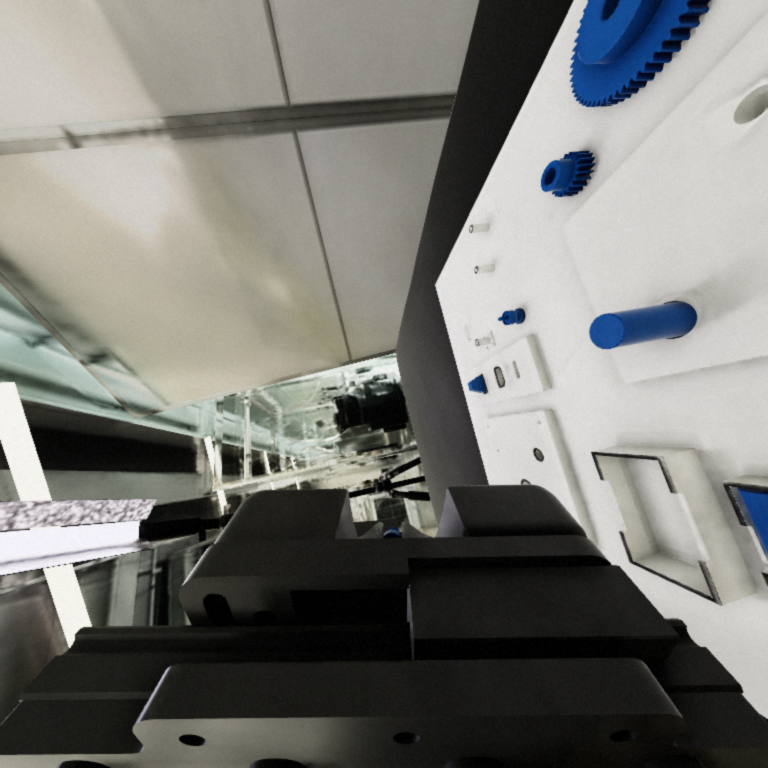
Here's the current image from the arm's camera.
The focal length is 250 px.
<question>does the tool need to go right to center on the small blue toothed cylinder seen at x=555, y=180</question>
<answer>Yep</answer>
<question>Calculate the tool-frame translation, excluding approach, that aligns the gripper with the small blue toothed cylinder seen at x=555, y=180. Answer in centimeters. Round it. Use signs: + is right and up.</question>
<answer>10, 19</answer>
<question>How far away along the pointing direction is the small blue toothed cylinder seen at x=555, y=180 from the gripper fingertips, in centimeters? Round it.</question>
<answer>8</answer>
